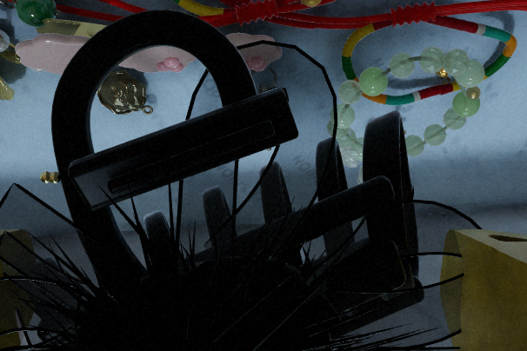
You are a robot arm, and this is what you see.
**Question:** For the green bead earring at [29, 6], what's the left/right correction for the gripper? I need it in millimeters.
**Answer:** Approximately 57 mm left.

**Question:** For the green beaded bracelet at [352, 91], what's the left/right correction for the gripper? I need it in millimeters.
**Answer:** Approximately 28 mm right.

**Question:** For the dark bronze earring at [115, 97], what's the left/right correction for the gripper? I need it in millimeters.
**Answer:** Approximately 44 mm left.

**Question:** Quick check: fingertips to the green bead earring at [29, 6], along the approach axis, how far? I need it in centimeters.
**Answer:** Still 6.0 cm.

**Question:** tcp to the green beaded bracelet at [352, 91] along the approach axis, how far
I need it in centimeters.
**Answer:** The green beaded bracelet at [352, 91]: 7.2 cm.

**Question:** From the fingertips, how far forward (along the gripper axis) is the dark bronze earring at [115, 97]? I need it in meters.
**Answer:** Roughly 0.077 m.

